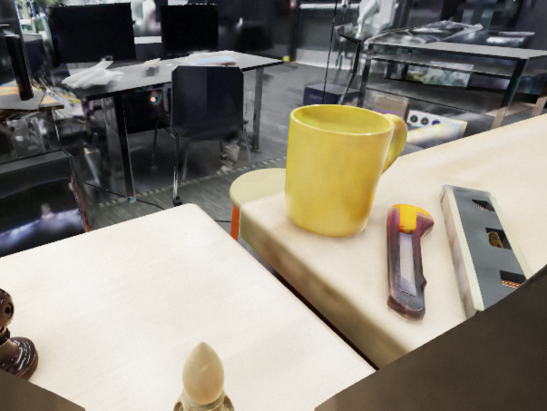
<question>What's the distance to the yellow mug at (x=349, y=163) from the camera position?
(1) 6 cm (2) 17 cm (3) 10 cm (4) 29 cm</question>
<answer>(4)</answer>
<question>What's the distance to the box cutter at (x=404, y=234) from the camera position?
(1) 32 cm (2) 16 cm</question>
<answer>(1)</answer>
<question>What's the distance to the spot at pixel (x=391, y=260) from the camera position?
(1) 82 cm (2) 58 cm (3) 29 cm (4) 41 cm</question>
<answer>(3)</answer>
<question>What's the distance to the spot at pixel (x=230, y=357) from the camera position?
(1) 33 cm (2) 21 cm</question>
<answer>(2)</answer>
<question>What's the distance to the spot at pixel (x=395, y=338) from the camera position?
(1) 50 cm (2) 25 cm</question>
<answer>(2)</answer>
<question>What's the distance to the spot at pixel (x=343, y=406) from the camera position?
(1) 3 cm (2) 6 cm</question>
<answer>(2)</answer>
